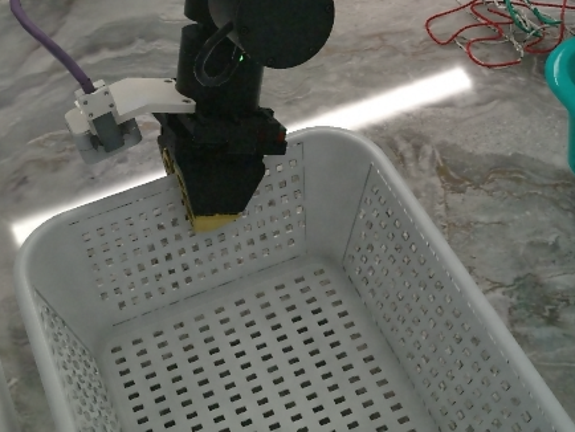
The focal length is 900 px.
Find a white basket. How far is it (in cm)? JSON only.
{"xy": [49, 310], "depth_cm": 59.0}
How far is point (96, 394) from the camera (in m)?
0.59
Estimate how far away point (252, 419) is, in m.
0.61
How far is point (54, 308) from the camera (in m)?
0.60
